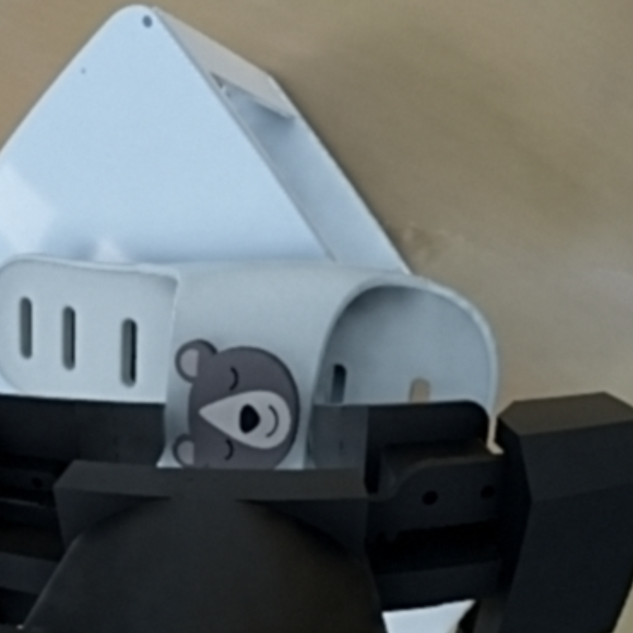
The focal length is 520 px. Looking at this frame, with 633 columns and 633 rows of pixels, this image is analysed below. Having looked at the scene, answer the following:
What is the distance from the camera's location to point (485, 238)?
330mm

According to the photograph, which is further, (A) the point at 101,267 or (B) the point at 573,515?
(A) the point at 101,267

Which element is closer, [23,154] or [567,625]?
[567,625]

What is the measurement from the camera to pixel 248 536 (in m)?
0.064

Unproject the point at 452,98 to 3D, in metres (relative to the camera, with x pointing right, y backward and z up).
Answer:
(0.095, -0.320, 0.145)

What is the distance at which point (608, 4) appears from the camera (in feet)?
0.889

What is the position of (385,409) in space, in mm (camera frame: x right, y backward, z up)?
(15, -109, -20)

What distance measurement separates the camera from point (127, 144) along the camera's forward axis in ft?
0.752

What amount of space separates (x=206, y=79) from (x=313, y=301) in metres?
0.125

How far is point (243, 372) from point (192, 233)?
0.300ft

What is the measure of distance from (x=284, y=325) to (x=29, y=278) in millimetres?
151

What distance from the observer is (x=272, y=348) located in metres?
0.162

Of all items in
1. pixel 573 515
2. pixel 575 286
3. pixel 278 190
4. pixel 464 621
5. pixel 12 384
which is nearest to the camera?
pixel 573 515

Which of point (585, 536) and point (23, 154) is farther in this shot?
point (23, 154)

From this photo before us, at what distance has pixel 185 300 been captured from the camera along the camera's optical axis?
163mm

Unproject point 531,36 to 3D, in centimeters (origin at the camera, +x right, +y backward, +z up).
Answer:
(15.1, -29.4, 18.5)

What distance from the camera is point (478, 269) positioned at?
33.5 cm

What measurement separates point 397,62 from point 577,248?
0.579 feet

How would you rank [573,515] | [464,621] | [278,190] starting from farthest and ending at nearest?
[278,190], [464,621], [573,515]

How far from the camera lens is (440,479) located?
0.093 meters

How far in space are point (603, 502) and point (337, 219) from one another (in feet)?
0.940

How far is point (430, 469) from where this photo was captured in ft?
0.303
